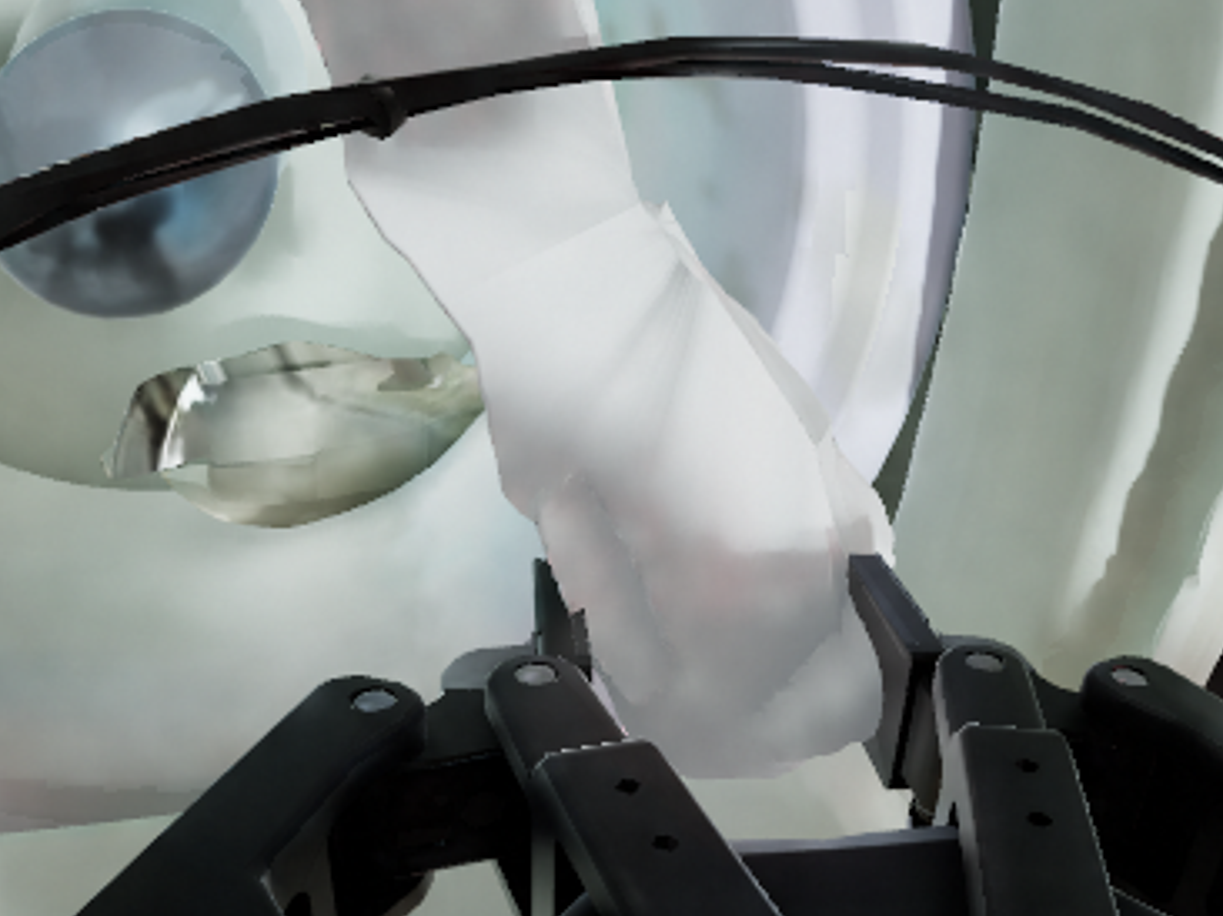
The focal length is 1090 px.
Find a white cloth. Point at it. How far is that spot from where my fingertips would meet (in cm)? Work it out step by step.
Where the fingertips would meet: at (704, 609), depth ≈ 17.2 cm
White cloth: at (673, 396), depth ≈ 14.9 cm
Forward = object depth − fingertip depth = 14.9 − 17.2 = -2.3 cm
Right of the fingertips ≈ -0.8 cm
Down from the fingertips ≈ -3.2 cm
Straight-line distance = √(forward² + right² + down²) = √((-2.3)² + (-0.8)² + (-3.2)²) = 4.0 cm
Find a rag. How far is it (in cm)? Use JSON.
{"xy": [282, 463], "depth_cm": 48.2}
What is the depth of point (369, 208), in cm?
13.5
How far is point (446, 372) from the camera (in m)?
0.495
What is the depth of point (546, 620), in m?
0.145
